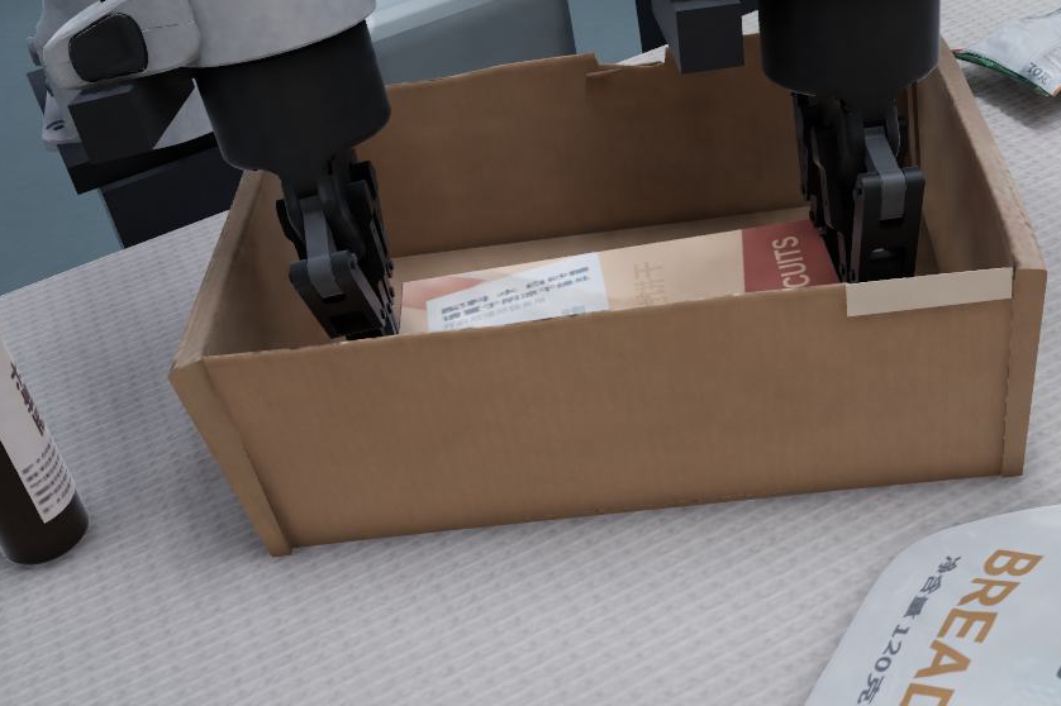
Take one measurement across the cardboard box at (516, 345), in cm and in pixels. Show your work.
Actual span ≈ 35.8 cm
Opposite edges: (186, 409), (1038, 244)
Span in pixels = sqrt((1038 - 186)^2 + (409 - 244)^2) = 868 px
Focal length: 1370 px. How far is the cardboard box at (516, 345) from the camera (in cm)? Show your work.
Distance from the camera = focal length * actual span / span in pixels = 1370 * 35.8 / 868 = 56.5 cm
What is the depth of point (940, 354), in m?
0.564
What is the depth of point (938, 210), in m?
0.720
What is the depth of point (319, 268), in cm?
55.4
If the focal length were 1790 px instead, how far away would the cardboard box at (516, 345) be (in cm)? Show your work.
Distance from the camera = focal length * actual span / span in pixels = 1790 * 35.8 / 868 = 73.8 cm
